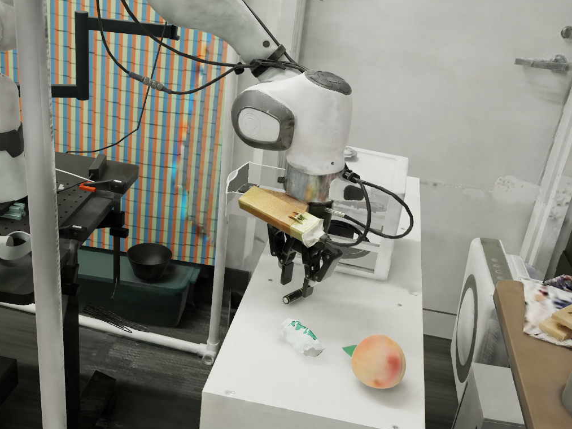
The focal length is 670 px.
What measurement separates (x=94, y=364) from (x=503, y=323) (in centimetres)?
139.0

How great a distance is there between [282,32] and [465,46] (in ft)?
1.94

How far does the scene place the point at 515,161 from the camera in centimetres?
229.8

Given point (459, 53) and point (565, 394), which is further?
point (459, 53)

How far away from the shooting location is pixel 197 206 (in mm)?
2315

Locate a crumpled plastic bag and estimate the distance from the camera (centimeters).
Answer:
(297, 337), 99.1 centimeters

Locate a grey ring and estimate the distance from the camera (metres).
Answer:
(5, 245), 1.218 metres

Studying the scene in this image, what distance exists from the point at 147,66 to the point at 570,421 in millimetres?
1625

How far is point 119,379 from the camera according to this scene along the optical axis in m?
2.13

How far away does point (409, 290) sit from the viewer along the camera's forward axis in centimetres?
118.3

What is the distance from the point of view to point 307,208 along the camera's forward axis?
97.5cm

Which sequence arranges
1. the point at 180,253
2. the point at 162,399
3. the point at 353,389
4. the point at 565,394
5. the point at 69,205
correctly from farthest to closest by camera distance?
the point at 180,253
the point at 162,399
the point at 69,205
the point at 565,394
the point at 353,389

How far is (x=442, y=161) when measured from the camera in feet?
7.67

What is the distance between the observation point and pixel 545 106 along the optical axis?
7.237 feet

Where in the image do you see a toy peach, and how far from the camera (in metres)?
(383, 357), 0.898 metres

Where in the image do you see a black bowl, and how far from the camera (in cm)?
(146, 257), 235.9 cm

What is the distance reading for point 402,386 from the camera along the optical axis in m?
0.95

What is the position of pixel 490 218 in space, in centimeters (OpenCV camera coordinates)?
(72.9, 1.5, 239.9)

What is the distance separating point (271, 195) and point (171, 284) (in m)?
1.38

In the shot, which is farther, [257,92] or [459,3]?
[459,3]

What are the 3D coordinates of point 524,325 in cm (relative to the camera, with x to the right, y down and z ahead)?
(44.6, 20.8, 126.1)
